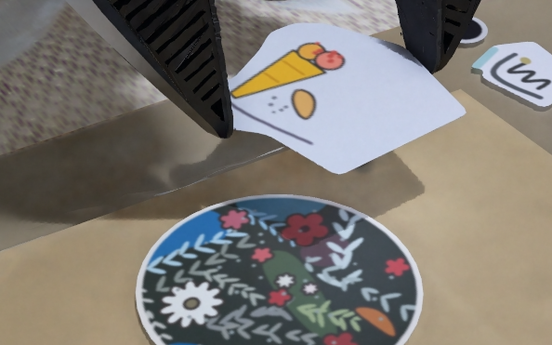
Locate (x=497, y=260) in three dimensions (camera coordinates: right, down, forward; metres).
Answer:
(0.048, 0.019, 0.250)

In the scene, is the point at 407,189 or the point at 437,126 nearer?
the point at 437,126

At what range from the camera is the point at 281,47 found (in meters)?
0.275

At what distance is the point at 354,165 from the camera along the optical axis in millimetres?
237

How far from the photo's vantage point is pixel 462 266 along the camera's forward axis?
0.249 m

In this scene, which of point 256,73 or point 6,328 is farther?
point 256,73

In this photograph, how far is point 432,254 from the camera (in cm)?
25.2

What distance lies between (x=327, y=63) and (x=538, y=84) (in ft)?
0.234

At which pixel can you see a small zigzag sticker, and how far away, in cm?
(542, 77), 31.2 cm

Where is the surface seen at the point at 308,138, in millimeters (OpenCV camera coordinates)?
(7, -7, 246)

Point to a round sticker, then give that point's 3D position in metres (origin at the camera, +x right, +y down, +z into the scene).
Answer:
(312, 272), at (0.008, 0.021, 0.245)

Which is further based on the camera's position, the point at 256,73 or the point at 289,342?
the point at 256,73

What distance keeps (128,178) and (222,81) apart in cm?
5.3

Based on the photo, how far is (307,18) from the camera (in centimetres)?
35.2

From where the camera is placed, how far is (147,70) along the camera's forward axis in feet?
0.781

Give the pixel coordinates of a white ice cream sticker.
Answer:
(326, 108)

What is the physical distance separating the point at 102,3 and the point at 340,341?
0.081 metres

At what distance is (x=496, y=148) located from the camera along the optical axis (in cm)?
28.5

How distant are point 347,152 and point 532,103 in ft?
0.277

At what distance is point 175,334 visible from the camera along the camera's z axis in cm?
23.1
